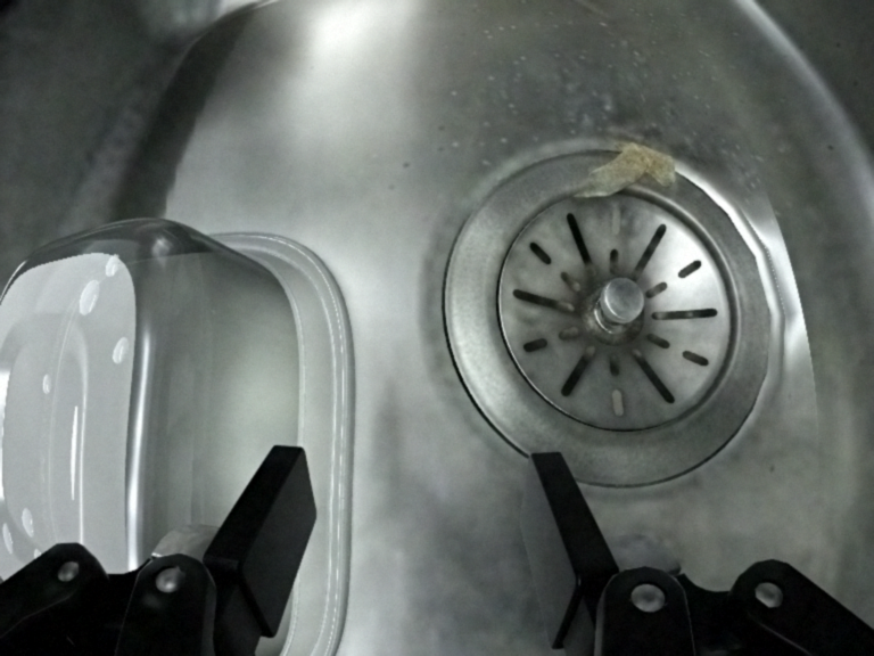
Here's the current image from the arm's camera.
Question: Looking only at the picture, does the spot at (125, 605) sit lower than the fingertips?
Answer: Yes.

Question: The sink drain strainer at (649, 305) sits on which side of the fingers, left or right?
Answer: Right.

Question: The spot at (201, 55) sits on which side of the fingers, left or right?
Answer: Left.

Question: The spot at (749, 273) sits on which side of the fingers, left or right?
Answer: Right.

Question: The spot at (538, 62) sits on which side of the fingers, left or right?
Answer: Right.

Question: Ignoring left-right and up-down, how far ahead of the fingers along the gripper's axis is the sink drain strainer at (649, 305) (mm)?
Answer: About 51 mm.

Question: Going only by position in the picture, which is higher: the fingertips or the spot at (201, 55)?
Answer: The spot at (201, 55).

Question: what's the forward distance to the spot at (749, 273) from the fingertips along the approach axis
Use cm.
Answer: About 3.4 cm.

